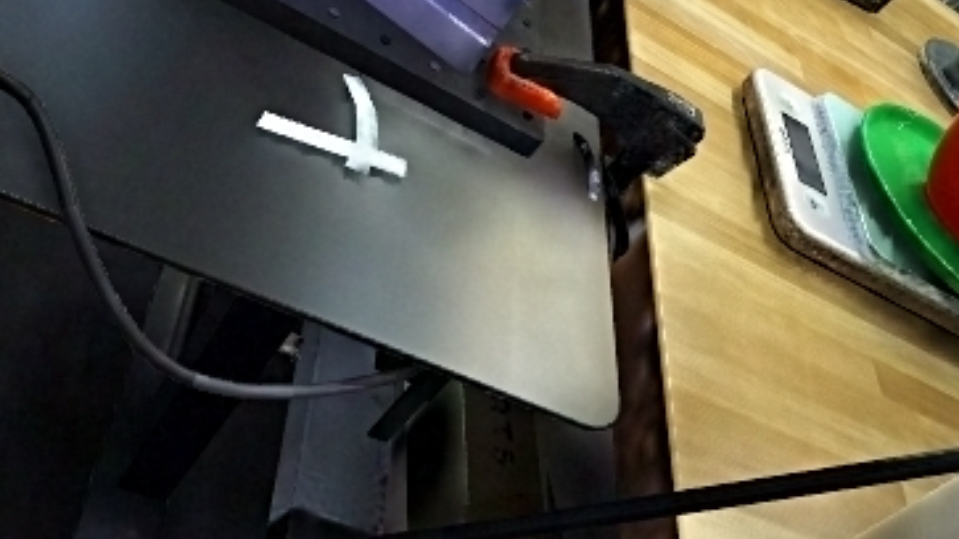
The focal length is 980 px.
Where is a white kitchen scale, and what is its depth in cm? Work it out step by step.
Position in the image: (799, 186)
Endpoints: (745, 78), (942, 329)
Size in the image = √((942 - 745)² + (329 - 78)²) = 319 px
Real size ≈ 19.3 cm
Depth = focal length · real size / size in the image = 980 · 19.3 / 319 = 59.3 cm
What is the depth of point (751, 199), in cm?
55.9
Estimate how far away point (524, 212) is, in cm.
44.1
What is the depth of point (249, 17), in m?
0.413
